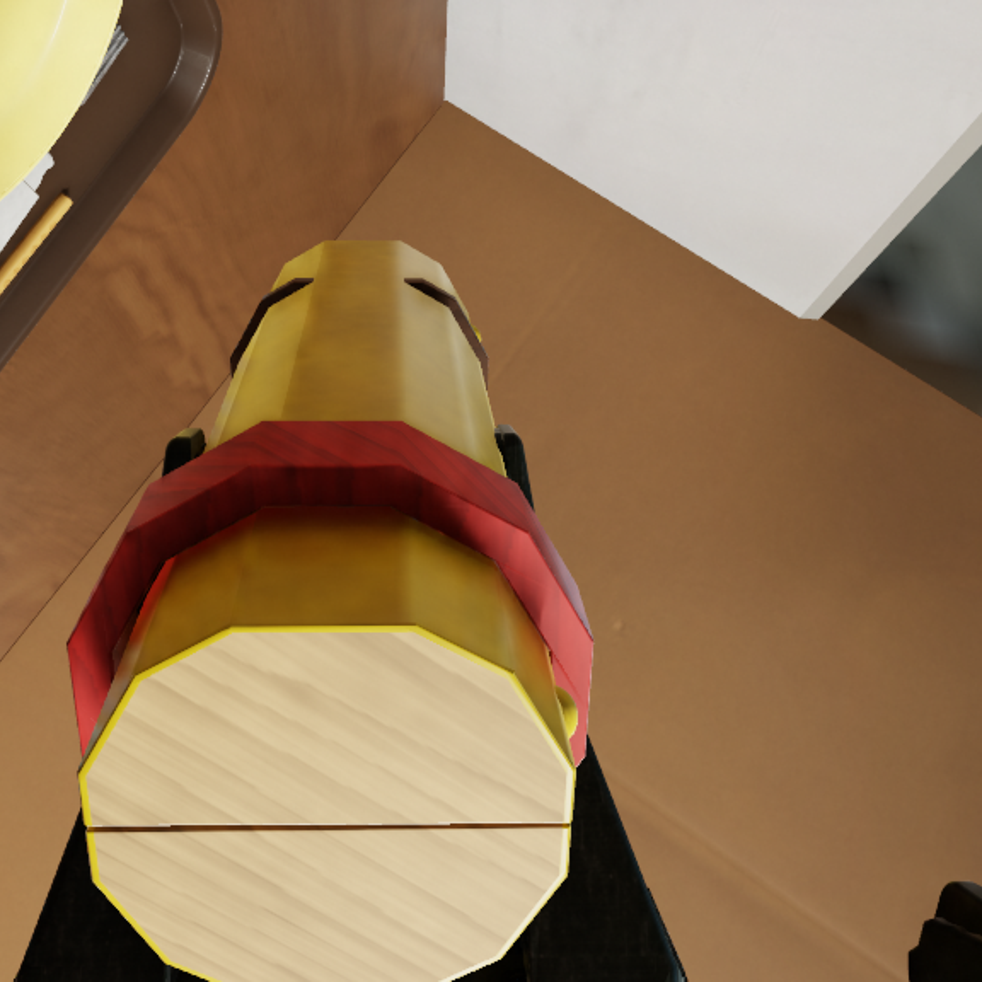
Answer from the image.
What vertical correction in the tool frame aligns the tool tip with the spot at pixel (335, 253) (m)?

Up: 0.025 m.

How far away from the fingertips is the ring (m)?

About 0.039 m.

Test item: indicate whether the spot at pixel (614, 839) is located left or right of the gripper.

Right.

Where's the spot at pixel (335, 253) relative to the claw, left or right?

Left.

